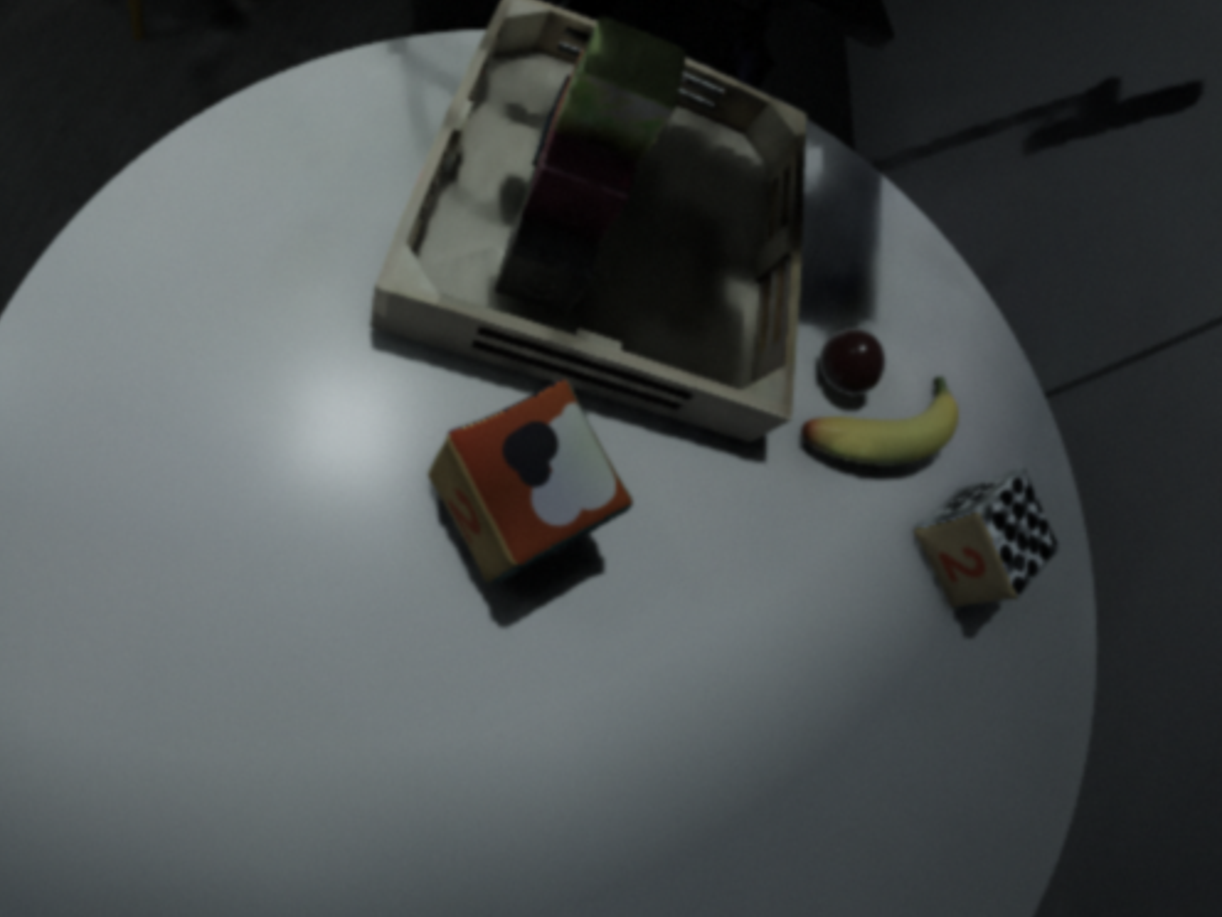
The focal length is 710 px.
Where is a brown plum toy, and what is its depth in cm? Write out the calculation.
Position in the image: (848, 353)
Endpoints: (852, 328), (852, 393)
Span in pixels = 393 − 328 = 65 px
Actual span ≈ 5.1 cm
Depth = focal length × actual span ÷ span in pixels = 710 × 5.1 ÷ 65 = 55.7 cm
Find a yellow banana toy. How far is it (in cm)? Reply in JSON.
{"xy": [893, 440], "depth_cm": 52.0}
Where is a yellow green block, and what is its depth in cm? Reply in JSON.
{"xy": [624, 104], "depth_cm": 35.9}
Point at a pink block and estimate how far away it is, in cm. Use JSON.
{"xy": [567, 195], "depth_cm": 39.7}
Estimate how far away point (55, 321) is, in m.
0.342
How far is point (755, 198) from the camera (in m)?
0.579
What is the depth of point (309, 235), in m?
0.427
